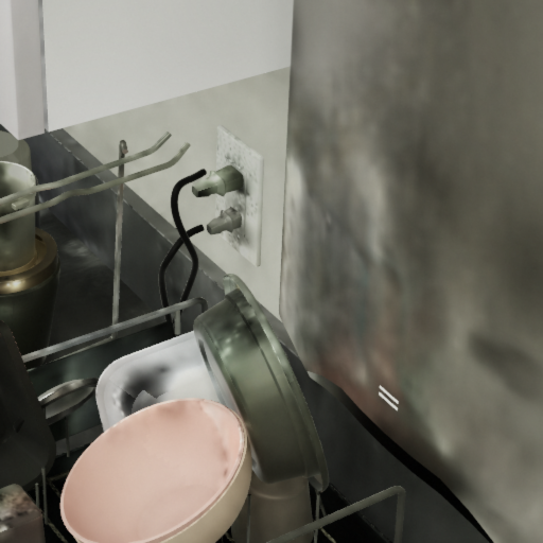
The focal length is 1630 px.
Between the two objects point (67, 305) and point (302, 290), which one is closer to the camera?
point (302, 290)

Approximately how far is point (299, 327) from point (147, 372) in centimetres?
26.0

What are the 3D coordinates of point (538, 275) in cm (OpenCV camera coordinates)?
(13.5, 0.2, 82.3)

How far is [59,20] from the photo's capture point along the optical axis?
1.02 meters

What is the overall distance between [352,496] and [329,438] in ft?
0.18

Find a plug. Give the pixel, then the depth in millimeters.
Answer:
[221,223], 1482 millimeters

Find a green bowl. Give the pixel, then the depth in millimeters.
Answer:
(294, 445), 1185 millimeters

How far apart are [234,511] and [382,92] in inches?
15.85

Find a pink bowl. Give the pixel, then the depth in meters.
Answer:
(135, 490), 1.251 meters

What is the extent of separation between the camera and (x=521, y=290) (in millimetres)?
835

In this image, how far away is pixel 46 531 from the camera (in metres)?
1.37

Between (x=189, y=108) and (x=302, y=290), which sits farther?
(x=189, y=108)

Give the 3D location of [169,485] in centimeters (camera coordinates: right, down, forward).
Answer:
(-7.9, 16.4, 125.1)

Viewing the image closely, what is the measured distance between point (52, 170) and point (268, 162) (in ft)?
1.43

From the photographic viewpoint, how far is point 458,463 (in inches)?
36.34

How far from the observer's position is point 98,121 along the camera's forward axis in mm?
1704

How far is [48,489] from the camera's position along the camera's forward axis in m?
1.41

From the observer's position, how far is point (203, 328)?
121.0cm

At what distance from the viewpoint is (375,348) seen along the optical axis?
955mm

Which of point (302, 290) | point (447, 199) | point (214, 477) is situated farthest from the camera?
point (214, 477)
